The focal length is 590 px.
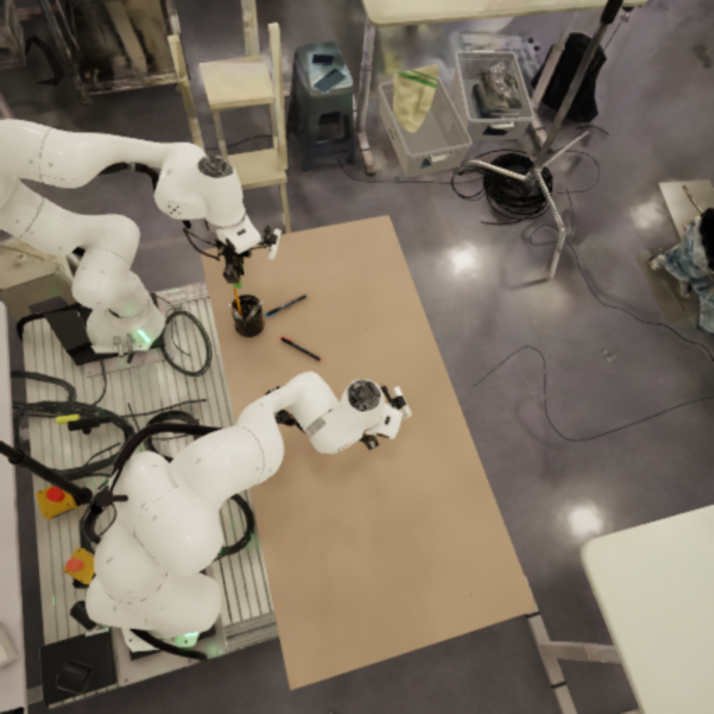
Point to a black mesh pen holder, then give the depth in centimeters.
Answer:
(253,331), 163.9 centimeters

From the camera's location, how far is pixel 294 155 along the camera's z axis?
10.233 feet

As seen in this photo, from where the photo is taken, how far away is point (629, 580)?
1.469 metres

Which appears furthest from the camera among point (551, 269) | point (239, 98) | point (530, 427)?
point (551, 269)

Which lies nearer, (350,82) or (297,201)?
(350,82)

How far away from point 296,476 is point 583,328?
6.015 feet

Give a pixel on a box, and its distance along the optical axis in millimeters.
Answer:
[410, 131], 3127 millimeters

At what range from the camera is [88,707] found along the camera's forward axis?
6.657ft

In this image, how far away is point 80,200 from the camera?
2.903 metres

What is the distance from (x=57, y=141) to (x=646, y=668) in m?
1.724

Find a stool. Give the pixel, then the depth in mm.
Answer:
(315, 113), 2791 mm

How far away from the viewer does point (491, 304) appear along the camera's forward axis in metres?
2.821

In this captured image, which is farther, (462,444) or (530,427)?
(530,427)

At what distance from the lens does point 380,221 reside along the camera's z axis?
1.868m

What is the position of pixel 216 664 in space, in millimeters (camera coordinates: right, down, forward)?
(-499, 1095, 2111)

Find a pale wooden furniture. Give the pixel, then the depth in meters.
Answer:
[241, 73], 2.390 meters

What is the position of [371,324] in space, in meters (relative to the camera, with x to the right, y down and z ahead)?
(0.042, -0.095, 1.713)

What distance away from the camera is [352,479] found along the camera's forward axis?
1521mm

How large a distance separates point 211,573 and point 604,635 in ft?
5.170

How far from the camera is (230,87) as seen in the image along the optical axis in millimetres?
2353

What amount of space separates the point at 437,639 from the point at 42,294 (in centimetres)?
187.5
